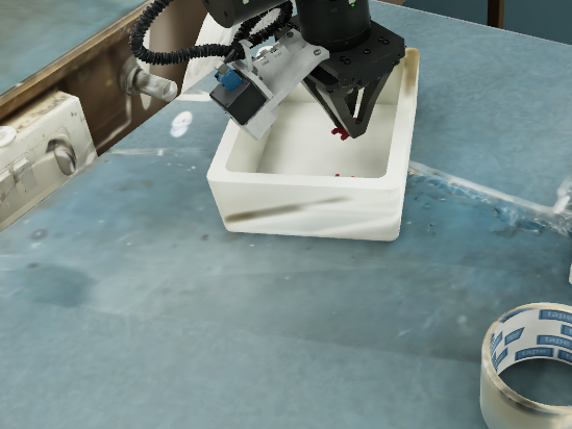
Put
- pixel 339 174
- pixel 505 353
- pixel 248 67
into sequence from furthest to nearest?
pixel 339 174 > pixel 248 67 > pixel 505 353

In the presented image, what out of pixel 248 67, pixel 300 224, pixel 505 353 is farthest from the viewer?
pixel 300 224

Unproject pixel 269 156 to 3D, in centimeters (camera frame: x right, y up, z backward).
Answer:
(-1.5, 5.3, -77.7)

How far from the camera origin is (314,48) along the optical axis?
0.666m

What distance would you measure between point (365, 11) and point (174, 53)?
0.154 meters

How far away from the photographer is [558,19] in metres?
2.333

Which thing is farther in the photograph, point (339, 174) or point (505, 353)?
point (339, 174)

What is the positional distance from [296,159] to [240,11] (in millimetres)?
205

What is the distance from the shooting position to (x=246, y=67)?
0.657 m

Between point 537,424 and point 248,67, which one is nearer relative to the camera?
point 537,424

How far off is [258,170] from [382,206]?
0.497ft

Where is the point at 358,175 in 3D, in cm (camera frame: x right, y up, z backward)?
(6.3, 3.4, -74.1)

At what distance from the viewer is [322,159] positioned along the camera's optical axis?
764mm

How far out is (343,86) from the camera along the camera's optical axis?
0.652 meters

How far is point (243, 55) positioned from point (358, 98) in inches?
7.70

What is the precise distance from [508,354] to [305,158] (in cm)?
27.9

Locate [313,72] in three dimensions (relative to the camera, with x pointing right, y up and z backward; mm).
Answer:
(22, 115, -686)

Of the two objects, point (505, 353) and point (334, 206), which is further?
point (334, 206)

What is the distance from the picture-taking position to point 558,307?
54.3 centimetres

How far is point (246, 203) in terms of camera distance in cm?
68.4

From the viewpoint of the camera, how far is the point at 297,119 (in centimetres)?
81.5

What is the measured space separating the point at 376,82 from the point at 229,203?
15.8cm

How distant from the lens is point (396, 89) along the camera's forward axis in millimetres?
802
